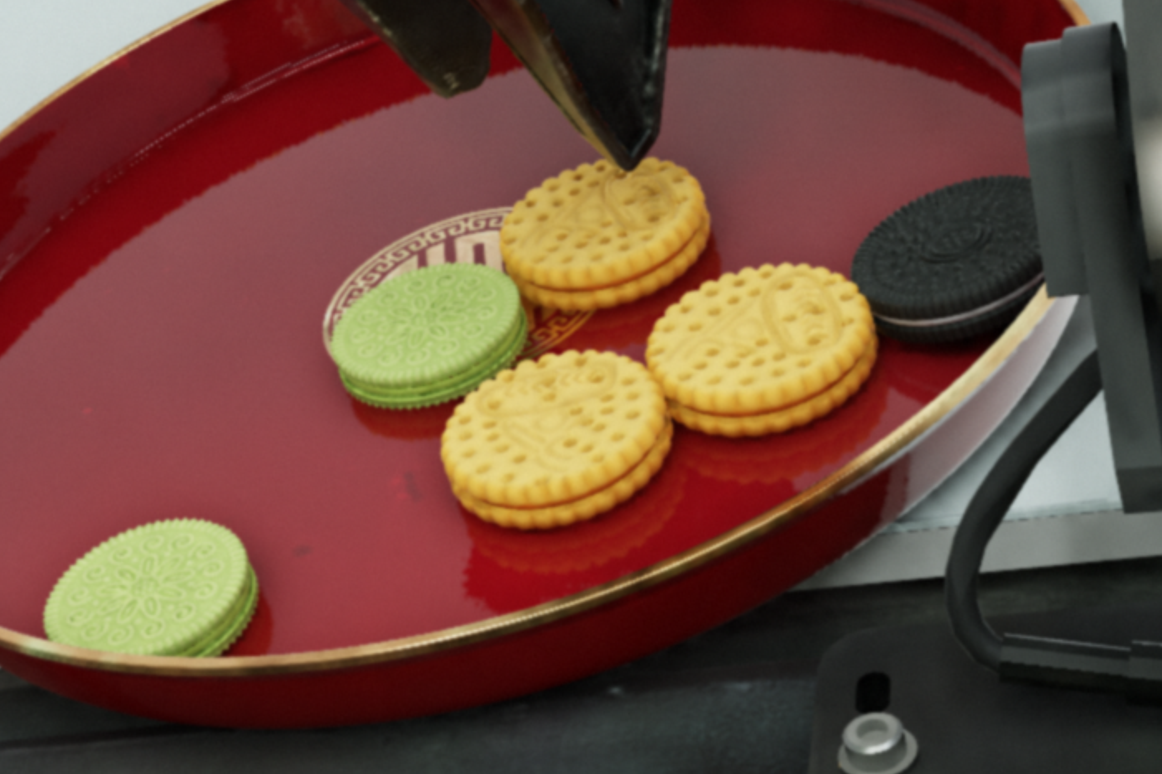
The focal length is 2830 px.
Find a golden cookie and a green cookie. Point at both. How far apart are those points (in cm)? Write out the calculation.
Golden cookie: at (824, 348), depth ≈ 58.0 cm
Green cookie: at (459, 335), depth ≈ 62.8 cm
Difference in the image plane ≈ 7.4 cm
Depth difference = 62.8 - 58.0 = 4.8 cm
Total distance = √(difference in the image plane² + depth difference²) = √(7.4² + 4.8²) = 8.8 cm
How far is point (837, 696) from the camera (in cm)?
48.8
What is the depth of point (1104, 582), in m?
0.55
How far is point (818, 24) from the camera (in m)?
0.71
